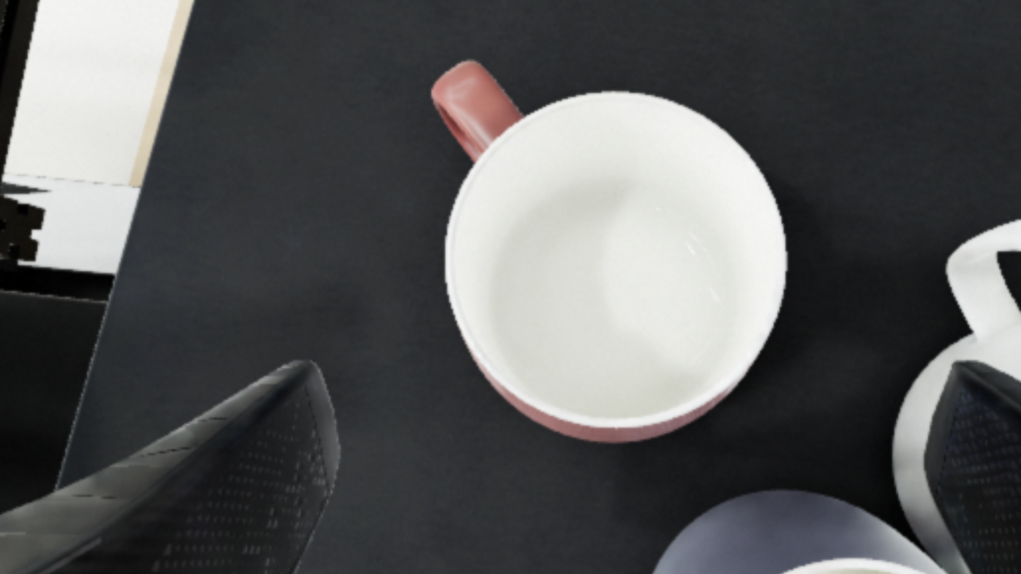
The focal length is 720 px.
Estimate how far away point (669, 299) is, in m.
0.249
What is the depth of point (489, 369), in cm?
16.4
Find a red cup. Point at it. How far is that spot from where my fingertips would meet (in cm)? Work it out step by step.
Where the fingertips would meet: pixel (630, 410), depth: about 11.9 cm
Red cup: pixel (632, 266), depth: about 25.1 cm
Forward = object depth - fingertip depth = 25.1 - 11.9 = 13.2 cm
Right of the fingertips: about 0.7 cm
Down from the fingertips: about -3.1 cm
Straight-line distance = sqrt(forward^2 + right^2 + down^2) = sqrt(13.2^2 + 0.7^2 + (-3.1)^2) = 13.6 cm
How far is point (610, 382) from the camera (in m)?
0.246
